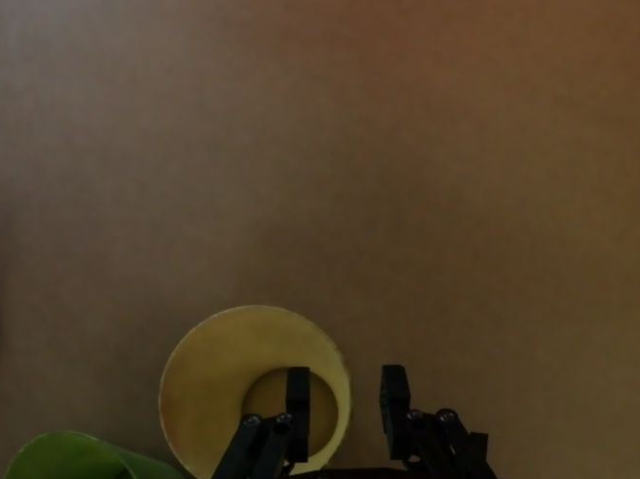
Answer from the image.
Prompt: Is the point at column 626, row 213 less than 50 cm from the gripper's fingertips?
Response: Yes

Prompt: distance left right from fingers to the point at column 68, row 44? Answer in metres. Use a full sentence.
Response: Taken left-right from the claw, the point at column 68, row 44 is located 0.242 m to the left.

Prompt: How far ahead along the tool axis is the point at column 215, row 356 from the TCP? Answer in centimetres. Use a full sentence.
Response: Projected onto the approach axis, the distance from the fingertips to the point at column 215, row 356 comes to 3.5 cm.

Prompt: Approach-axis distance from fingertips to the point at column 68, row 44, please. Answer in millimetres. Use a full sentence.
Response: Moving straight along its axis, the tool tip reaches the level of the point at column 68, row 44 after 297 mm.

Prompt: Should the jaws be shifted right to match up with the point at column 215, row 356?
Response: No

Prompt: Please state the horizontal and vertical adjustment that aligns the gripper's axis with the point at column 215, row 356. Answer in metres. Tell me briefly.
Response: Go 0.055 m to the left and 0.013 m down.

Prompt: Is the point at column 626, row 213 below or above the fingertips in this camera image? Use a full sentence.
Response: The point at column 626, row 213 appears above the fingertips in the camera image.

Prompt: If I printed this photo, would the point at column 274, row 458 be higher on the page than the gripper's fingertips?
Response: No.

